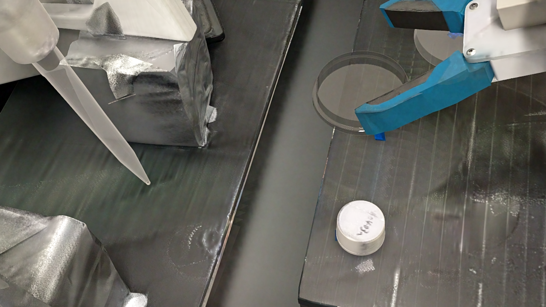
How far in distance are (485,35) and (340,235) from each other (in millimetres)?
199

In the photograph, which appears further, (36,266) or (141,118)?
(141,118)

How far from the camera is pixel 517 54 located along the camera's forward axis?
50.2cm

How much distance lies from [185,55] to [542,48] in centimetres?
27.9

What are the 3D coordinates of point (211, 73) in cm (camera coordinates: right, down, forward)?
(-6.1, -8.0, 65.5)

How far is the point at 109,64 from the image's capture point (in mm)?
534

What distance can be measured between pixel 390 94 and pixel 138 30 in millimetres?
215

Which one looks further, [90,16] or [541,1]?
[90,16]

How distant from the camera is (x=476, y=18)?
0.540 metres

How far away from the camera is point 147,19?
0.531 metres

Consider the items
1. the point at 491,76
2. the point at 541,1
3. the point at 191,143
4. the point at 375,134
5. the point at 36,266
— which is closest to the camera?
the point at 36,266

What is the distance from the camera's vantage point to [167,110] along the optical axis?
1.857ft

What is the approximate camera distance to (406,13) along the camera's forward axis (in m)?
0.597

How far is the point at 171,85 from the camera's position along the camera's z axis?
1.769 feet

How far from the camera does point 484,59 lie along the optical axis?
20.26 inches

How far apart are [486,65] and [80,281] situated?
347 mm

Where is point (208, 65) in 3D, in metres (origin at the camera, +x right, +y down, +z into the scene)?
(-0.063, -0.085, 0.637)
